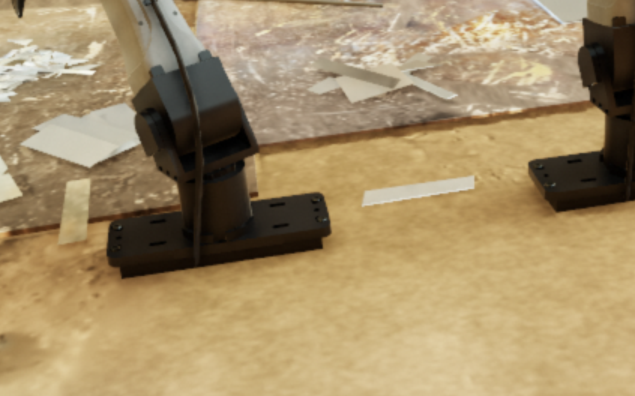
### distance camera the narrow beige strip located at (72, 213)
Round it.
approximately 107 centimeters

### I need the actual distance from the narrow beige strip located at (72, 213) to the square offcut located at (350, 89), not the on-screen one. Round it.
approximately 37 centimeters

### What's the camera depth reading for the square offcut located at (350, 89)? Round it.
approximately 127 centimeters

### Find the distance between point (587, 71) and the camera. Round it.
approximately 98 centimeters

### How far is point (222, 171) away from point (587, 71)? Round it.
approximately 34 centimeters

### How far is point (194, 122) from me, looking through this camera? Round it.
approximately 93 centimeters

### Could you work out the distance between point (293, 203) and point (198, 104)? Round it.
approximately 14 centimeters

